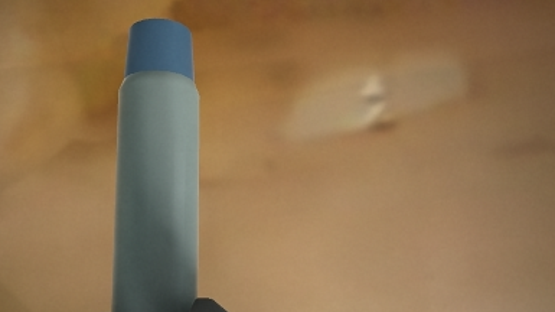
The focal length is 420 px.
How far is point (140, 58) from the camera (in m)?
0.067
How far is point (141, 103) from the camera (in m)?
0.065
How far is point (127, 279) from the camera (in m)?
0.062
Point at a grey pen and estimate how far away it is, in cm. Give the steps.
Location: (159, 143)
Edges: (114, 228), (198, 230)
Size in pixels = √((198 − 114)² + (230 − 228)²) = 84 px
Actual size ≈ 1.3 cm
Depth = focal length × actual size ÷ size in pixels = 420 × 1.3 ÷ 84 = 6.5 cm
